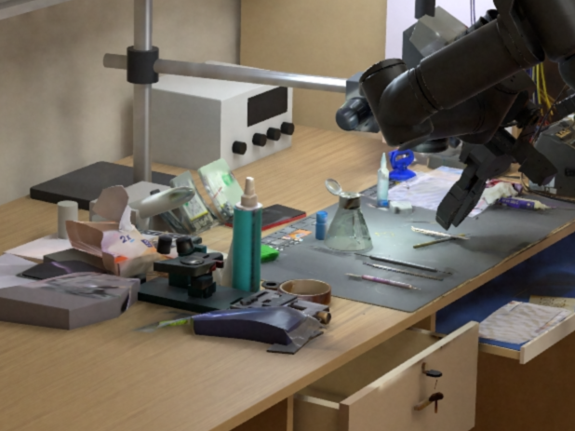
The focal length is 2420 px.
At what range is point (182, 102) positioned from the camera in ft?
14.648

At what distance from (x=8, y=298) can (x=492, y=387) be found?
53.38 inches

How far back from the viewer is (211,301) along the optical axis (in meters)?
3.744

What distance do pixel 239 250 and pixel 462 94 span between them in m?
0.458

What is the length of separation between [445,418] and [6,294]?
2.319ft

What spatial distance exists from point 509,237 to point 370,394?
27.08 inches

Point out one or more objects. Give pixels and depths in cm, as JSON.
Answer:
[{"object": "teal glue bottle", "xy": [251, 217], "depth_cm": 377.4}, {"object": "flat grey slab", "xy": [60, 299], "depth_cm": 367.2}]

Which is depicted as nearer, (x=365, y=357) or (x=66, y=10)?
(x=365, y=357)

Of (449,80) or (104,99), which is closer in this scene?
(449,80)

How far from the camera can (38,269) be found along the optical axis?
3.829m

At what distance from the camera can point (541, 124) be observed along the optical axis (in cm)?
445.5

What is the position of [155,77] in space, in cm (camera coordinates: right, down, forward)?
(-22.9, -24.0, 422.4)

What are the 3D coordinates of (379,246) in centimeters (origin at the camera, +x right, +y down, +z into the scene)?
(15.4, 5.2, 406.6)

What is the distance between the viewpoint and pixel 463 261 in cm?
399.8

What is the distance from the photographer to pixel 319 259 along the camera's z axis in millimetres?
3992

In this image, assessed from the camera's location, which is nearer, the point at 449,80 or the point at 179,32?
the point at 449,80

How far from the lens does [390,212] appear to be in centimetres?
425.1

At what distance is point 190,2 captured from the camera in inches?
184.95
